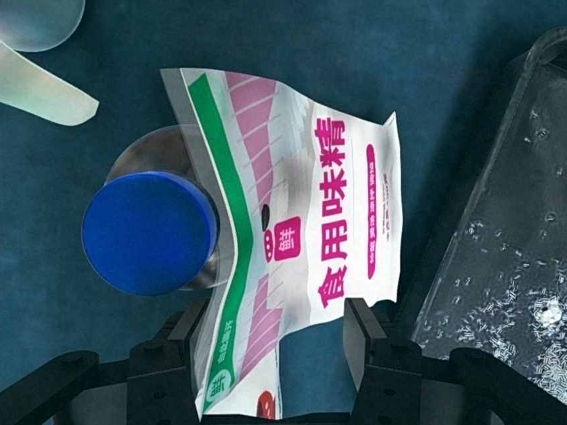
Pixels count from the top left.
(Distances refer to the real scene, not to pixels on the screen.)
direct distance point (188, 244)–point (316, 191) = 7 cm
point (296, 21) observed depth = 23 cm
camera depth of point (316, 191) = 15 cm
